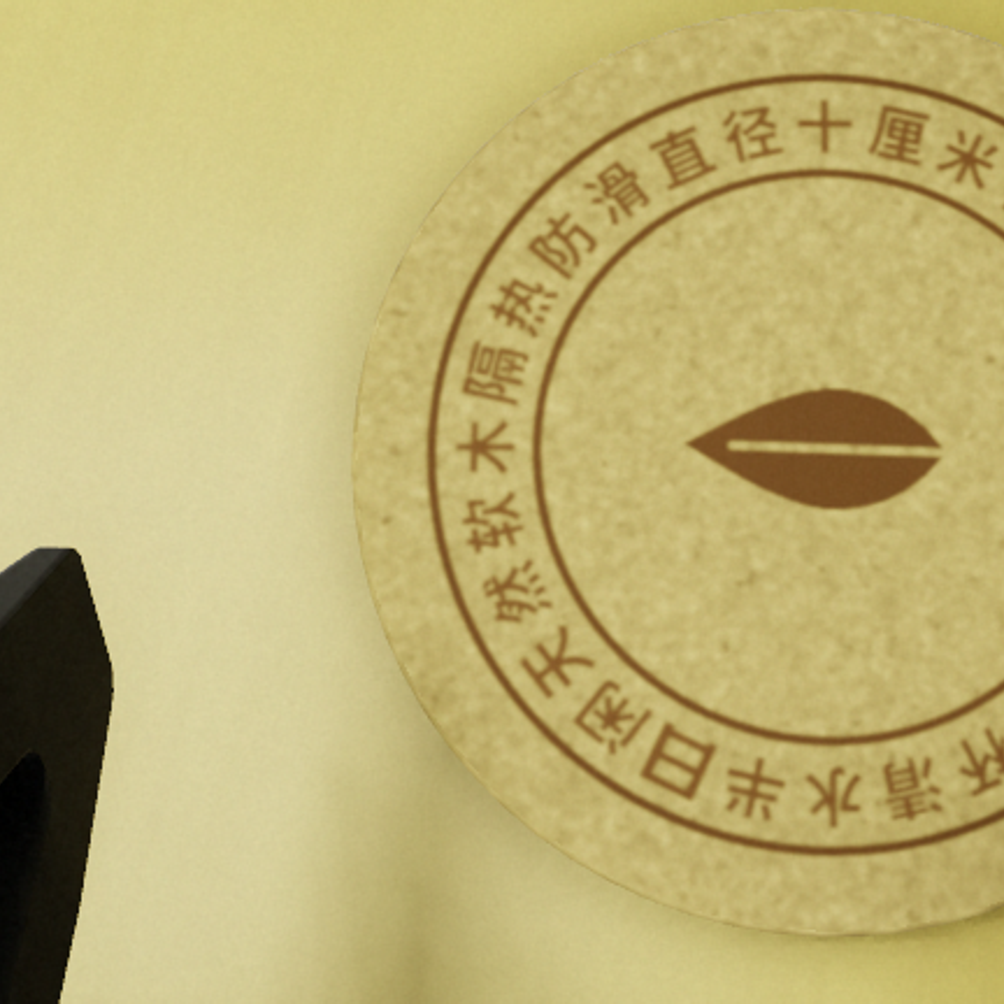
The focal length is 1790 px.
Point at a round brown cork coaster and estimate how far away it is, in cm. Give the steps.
Pixel: (895, 484)
Opposite edges: (825, 9), (825, 936)
Span in the image = 936 − 9 = 927 px
True span ≈ 9.9 cm
Depth = focal length × true span ÷ span in the image = 1790 × 9.9 ÷ 927 = 19.1 cm
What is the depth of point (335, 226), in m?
0.20
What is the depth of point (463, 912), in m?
0.18
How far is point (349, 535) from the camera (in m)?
0.19
